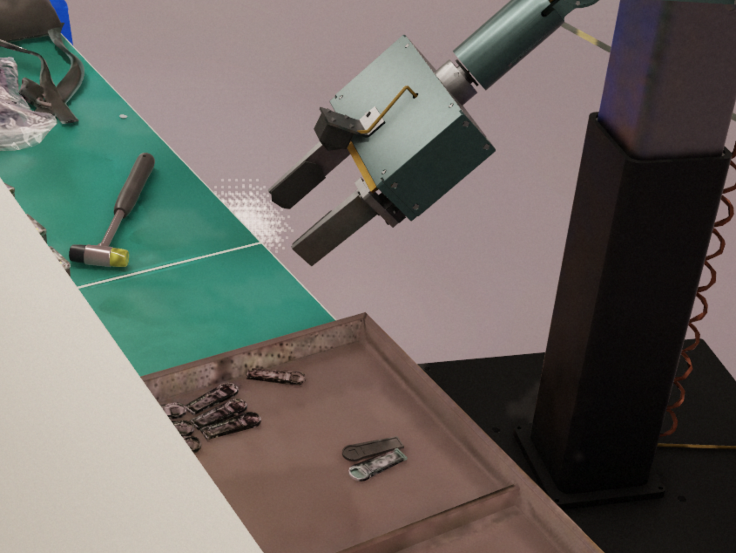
Prompt: Taking depth into account, what's the distance between pixel [384, 372] and the small hammer near [93, 255]? (Unit: m) Just the number.
Response: 0.35

Prompt: Taking depth into account, what's the distance between pixel [303, 440] and pixel [12, 16]? (Unit: m) Just the number.
Response: 0.98

Prompt: Taking depth into account, what's the distance between pixel [696, 13] and pixel [577, 320]? (Unit: m) Just the number.
Response: 0.45

Prompt: Taking depth into account, what's the distance between pixel [593, 369] and pixel [672, 546]? (Unit: m) Just the number.
Response: 0.28

Prompt: Compute the depth of the small hammer near [93, 255] in camera coordinates. (Unit: m) Just the number.
Response: 1.31

Prompt: Of pixel [593, 369] and pixel [303, 440], which lies nearer to the camera?
Response: pixel [303, 440]

Prompt: What's the distance to pixel [384, 372] from the camera position? (Unit: m) Just the number.
Response: 1.19

Prompt: distance camera pixel [696, 13]
(Unit: m) Just the number.
Response: 1.39

